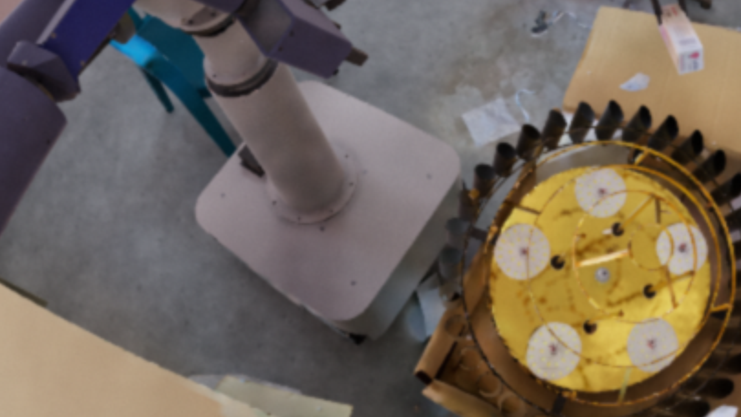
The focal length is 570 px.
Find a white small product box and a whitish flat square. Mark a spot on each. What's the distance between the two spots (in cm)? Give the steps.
White small product box: pixel (677, 44), depth ≈ 70.4 cm
Whitish flat square: pixel (489, 119), depth ≈ 184.8 cm
Difference in the image plane ≈ 6.3 cm
Depth difference = 184.8 - 70.4 = 114.4 cm
Total distance = √(difference in the image plane² + depth difference²) = √(6.3² + 114.4²) = 114.6 cm
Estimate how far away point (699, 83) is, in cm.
86.0
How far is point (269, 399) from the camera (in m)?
0.970
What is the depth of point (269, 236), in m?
1.449
